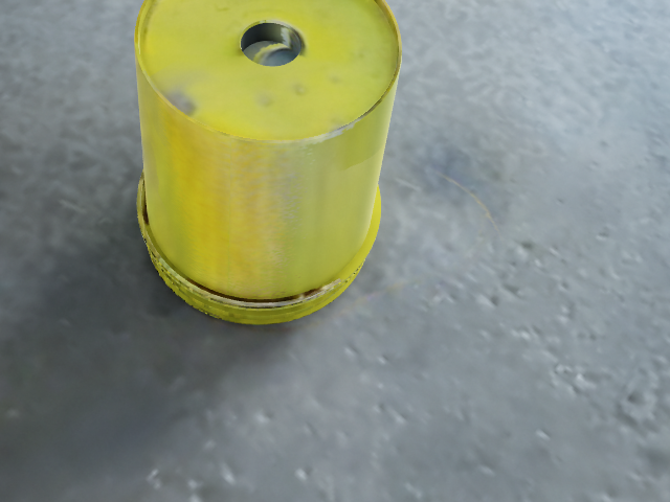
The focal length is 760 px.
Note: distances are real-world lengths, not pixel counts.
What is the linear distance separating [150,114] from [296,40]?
0.163 meters

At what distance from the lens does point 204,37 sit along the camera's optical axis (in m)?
0.732

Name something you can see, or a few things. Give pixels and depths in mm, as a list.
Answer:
- yellow bucket [265,202]: 746 mm

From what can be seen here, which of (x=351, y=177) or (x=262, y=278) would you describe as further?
(x=262, y=278)

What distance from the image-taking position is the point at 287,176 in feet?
2.340

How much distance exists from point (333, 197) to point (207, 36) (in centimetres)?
20.0

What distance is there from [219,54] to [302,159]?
0.133 m

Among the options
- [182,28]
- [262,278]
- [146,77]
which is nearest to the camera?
[146,77]

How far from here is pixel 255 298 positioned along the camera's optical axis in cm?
91.6

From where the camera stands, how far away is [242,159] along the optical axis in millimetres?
690

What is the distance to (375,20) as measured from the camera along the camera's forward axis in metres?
0.769

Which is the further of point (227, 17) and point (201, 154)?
point (227, 17)

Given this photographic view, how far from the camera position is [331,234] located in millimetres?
843

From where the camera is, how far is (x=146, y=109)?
730 millimetres

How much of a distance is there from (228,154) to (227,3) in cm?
17.3

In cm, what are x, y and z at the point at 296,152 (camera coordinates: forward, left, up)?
(68.5, 3.4, 8.9)

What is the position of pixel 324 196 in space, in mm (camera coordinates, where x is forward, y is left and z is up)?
(764, 11, 55)

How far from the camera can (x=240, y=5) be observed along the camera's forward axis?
75.7 centimetres
